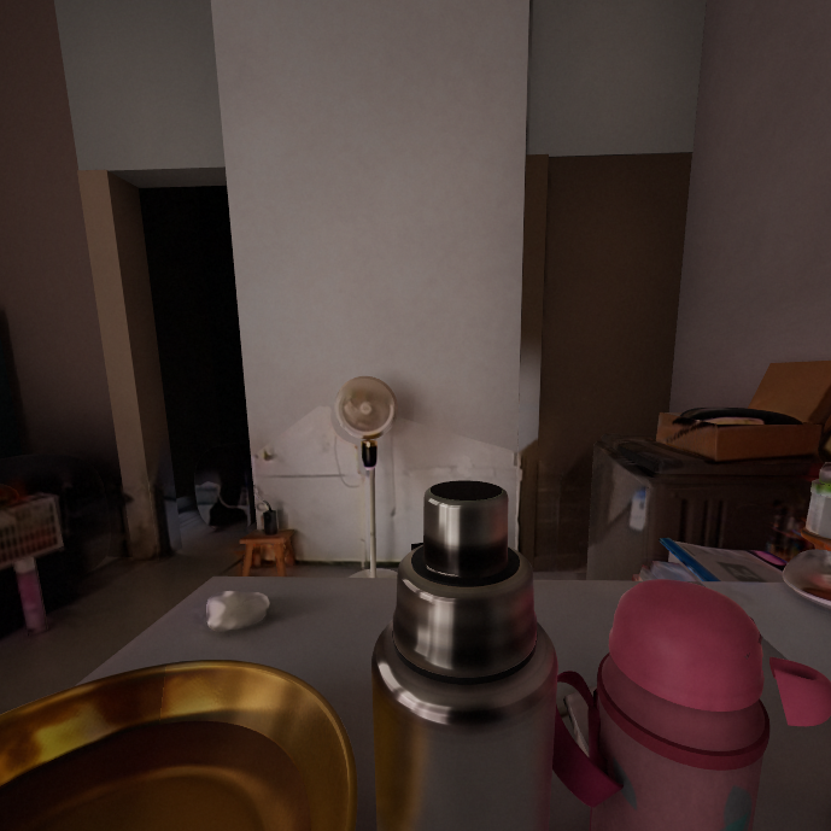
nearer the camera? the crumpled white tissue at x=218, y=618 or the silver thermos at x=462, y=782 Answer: The silver thermos is nearer the lens.
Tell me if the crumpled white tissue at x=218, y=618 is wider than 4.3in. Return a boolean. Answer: False
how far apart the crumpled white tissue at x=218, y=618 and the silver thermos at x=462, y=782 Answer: About 19.4in.
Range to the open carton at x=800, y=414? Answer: 46.3in.
